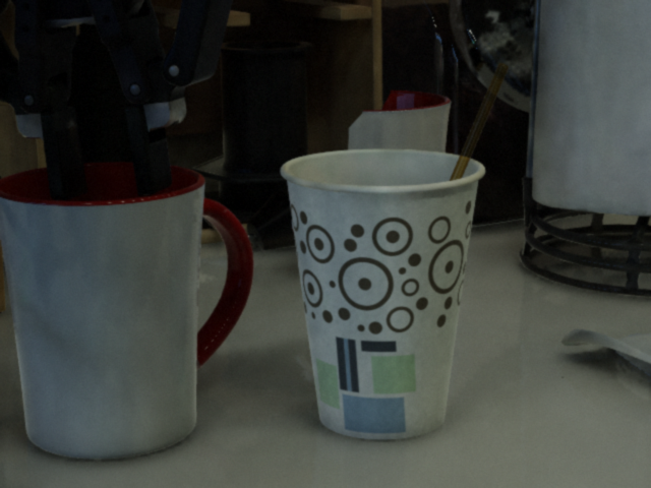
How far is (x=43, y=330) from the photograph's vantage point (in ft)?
1.873

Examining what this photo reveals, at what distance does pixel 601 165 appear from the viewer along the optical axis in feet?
2.692

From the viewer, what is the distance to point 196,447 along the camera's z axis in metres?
0.596

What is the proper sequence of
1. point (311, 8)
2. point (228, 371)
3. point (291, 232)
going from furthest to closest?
point (311, 8), point (291, 232), point (228, 371)

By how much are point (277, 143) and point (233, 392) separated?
357 millimetres

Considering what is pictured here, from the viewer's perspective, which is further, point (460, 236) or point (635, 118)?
point (635, 118)

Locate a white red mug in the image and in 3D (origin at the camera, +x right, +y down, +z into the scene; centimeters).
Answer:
(90, 344), at (-9.7, 4.1, 56.7)

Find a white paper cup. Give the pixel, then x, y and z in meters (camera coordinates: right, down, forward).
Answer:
[366,331], at (0.017, 0.037, 0.583)

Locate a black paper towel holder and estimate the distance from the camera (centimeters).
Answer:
(545, 216), 88.0 centimeters

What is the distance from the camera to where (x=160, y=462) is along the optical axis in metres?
0.581

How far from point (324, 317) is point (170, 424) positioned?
0.265ft

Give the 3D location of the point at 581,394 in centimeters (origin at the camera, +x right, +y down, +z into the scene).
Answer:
(12.2, 7.2, 65.5)

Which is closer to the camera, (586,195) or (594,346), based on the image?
(594,346)

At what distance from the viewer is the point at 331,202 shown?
0.567 m

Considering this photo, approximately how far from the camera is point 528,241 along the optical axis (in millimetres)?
873

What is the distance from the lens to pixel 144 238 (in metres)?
0.560

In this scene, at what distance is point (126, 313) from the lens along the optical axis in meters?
0.566

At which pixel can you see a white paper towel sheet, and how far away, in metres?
[637,352], 0.663 metres

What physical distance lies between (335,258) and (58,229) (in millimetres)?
114

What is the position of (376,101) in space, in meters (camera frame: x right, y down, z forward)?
(0.037, -0.102, 0.988)

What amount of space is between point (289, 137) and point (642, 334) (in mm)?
357
